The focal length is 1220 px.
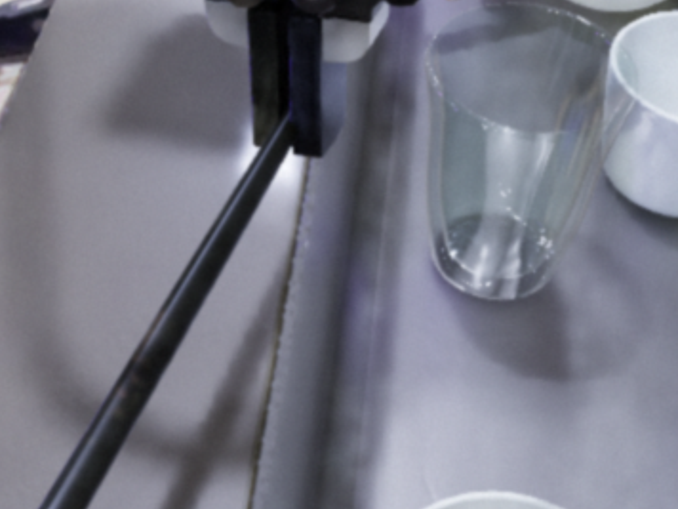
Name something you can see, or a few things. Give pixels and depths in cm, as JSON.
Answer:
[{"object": "clear glass", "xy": [564, 111], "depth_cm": 54.3}, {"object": "black chopstick", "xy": [80, 477], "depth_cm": 21.7}]

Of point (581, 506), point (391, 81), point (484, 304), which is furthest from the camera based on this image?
point (391, 81)

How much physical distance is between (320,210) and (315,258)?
2.3 centimetres

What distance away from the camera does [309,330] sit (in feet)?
1.475

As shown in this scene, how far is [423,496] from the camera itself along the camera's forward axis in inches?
19.24

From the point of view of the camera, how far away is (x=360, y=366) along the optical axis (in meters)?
0.530

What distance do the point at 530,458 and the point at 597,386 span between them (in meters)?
0.051

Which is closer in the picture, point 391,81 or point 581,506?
point 581,506

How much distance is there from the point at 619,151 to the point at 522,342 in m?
0.113

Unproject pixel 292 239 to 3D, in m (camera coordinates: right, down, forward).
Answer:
(-0.013, -0.004, 0.332)

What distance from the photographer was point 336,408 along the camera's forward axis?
20.05 inches

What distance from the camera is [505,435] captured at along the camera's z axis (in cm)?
51.1

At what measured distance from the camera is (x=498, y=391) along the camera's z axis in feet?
1.725

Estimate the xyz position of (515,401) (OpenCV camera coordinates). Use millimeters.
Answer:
(76, 63, 523)

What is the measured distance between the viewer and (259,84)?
0.952 ft

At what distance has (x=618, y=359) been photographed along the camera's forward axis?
21.32 inches

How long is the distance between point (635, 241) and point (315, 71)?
0.344m
